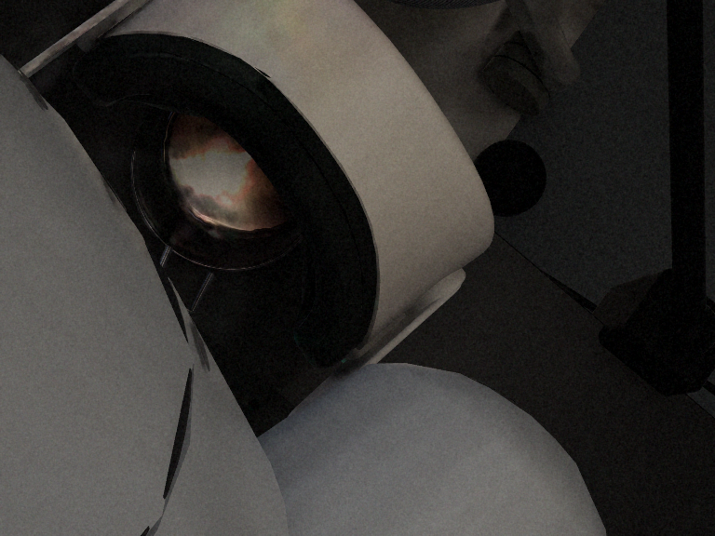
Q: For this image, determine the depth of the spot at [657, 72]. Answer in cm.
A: 170.9cm
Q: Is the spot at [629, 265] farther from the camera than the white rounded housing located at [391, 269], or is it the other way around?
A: the spot at [629, 265]
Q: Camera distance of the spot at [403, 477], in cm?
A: 44.7cm
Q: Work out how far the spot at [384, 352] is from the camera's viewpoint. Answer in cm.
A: 76.0cm
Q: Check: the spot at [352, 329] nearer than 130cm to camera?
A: yes
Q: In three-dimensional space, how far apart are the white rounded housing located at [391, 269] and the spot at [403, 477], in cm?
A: 30.3cm
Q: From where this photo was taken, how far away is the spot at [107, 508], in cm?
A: 27.7cm
